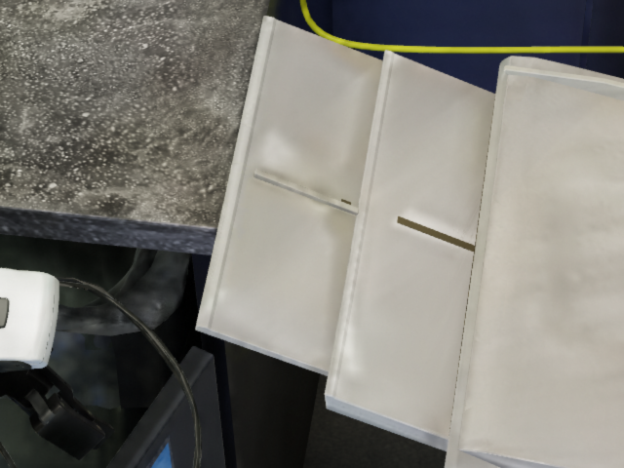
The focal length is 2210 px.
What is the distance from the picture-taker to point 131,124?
170.7cm

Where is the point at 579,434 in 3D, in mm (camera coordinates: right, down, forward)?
(186, 139, 1536)

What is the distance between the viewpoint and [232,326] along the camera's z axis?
1.514 meters

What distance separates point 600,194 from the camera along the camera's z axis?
1.676 m

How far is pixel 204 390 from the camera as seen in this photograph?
1.800 metres

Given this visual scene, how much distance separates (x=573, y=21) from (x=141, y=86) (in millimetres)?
718

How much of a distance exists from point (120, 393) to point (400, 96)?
1.344 ft

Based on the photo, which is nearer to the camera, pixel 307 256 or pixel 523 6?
pixel 307 256

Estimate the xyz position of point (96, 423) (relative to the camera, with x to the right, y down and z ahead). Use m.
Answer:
(-0.158, 0.139, 1.617)

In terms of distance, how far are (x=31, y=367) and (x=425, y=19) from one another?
949 mm

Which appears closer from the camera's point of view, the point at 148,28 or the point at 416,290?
the point at 416,290

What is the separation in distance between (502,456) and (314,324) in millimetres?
159

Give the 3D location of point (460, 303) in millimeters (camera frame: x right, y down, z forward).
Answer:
(108, 51, 1604)

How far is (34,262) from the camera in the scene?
7.817 feet

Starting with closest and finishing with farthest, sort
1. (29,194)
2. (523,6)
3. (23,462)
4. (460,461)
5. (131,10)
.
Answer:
(460,461), (29,194), (131,10), (23,462), (523,6)

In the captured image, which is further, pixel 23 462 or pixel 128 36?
pixel 23 462

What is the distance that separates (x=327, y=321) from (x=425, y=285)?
92mm

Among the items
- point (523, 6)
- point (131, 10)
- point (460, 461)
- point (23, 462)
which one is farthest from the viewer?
point (523, 6)

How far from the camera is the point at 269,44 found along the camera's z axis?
1.662 meters

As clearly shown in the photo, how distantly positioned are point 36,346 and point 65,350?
0.392 metres

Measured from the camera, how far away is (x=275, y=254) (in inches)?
61.45

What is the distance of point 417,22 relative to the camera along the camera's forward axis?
7.707 ft

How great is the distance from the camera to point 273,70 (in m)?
1.651
